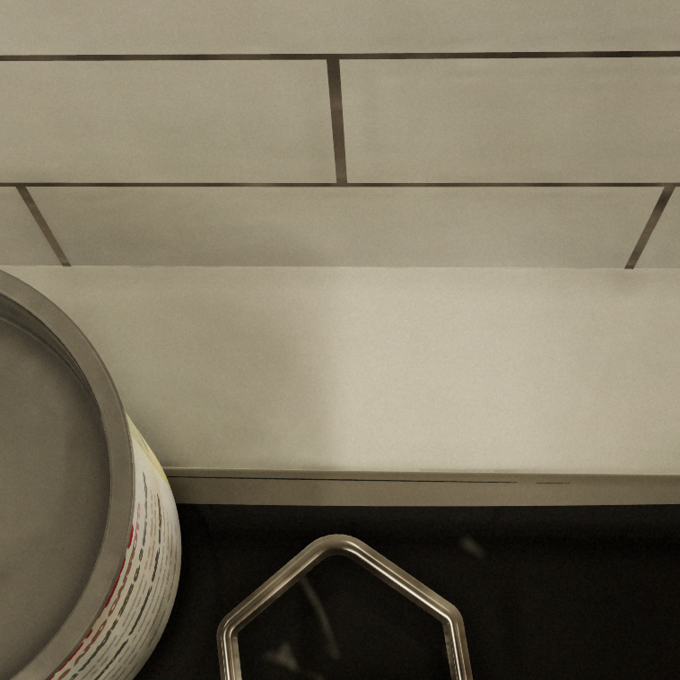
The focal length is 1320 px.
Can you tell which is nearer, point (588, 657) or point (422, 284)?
point (588, 657)

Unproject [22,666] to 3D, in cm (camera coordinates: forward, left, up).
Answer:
(16.6, 4.1, -4.2)

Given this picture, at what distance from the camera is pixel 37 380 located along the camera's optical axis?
7.01 inches

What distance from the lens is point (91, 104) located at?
0.588 ft

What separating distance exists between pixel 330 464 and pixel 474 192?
53 millimetres

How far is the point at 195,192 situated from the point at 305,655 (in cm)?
7.6

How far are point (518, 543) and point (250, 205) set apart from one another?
0.229 feet

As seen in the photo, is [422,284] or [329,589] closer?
[329,589]

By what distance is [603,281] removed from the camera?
234 mm

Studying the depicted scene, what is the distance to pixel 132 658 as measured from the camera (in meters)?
0.199

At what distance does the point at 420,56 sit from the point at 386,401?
0.251 ft

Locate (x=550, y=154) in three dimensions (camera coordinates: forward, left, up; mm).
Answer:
(193, -30, 26)

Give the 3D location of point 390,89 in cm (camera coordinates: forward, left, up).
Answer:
(17.5, -0.6, 3.2)

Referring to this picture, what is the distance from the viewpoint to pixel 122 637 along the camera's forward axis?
0.605 feet

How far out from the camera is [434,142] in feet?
0.620

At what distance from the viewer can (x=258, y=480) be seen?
0.720 ft

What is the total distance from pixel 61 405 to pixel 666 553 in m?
0.101

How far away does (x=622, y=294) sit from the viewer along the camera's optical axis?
0.765 ft

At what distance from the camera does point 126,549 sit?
6.38 inches

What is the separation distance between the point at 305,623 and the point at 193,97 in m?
0.087
